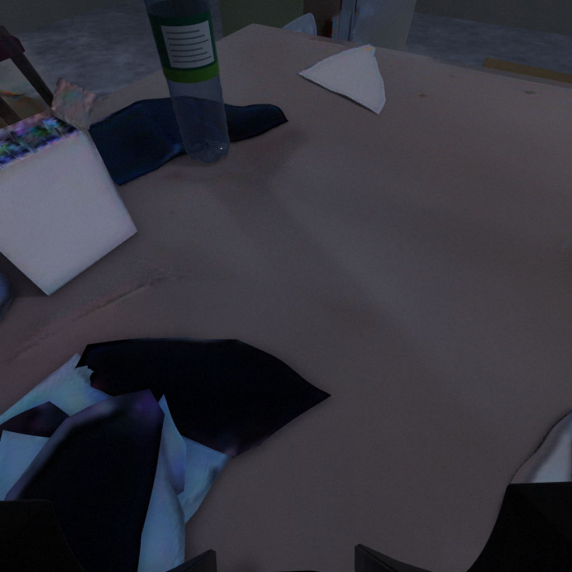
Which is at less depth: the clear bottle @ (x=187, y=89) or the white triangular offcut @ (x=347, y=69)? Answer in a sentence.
It's the clear bottle.
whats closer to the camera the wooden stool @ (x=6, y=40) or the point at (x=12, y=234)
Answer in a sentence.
The point at (x=12, y=234) is closer to the camera.
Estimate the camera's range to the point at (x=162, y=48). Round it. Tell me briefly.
Depth: 33cm.
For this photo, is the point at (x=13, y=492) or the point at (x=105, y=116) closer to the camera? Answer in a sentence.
That's the point at (x=13, y=492).
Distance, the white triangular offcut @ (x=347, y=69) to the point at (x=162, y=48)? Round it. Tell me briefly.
Approximately 44cm.
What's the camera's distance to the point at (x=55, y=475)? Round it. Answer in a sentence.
That's 20cm.
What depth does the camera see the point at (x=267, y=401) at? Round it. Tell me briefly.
Estimated at 25cm.
